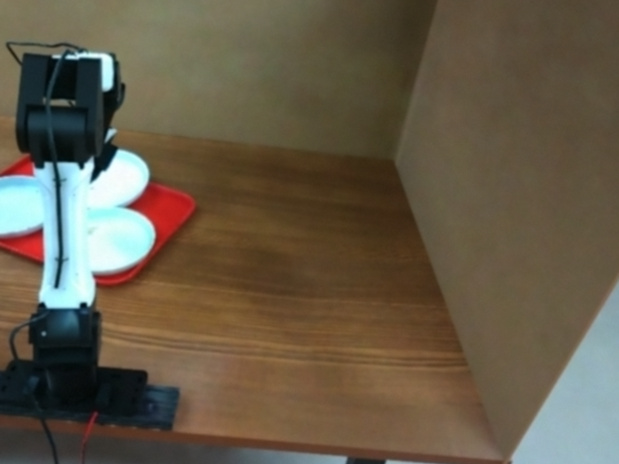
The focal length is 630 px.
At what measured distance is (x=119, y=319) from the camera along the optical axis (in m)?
1.06

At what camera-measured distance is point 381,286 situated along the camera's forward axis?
1.20 metres

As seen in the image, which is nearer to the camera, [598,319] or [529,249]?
[529,249]

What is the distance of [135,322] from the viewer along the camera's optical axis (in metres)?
1.06

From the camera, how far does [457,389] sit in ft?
3.40

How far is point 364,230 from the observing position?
4.368 feet

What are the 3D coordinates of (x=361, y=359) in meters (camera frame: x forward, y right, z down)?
(1.060, 0.086, 0.211)

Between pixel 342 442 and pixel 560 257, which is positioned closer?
pixel 560 257

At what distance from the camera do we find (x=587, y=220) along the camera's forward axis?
0.77 m

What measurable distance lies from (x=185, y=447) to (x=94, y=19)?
1.11 m

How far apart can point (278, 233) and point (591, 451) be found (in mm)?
1226

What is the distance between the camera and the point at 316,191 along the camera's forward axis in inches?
55.94

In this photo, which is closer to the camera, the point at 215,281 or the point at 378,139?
the point at 215,281

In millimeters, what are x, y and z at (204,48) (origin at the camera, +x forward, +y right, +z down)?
(1394, -237, -414)

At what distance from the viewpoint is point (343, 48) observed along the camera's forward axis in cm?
138.8

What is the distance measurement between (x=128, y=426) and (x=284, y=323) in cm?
30.9

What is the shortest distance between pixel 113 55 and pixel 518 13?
25.09 inches
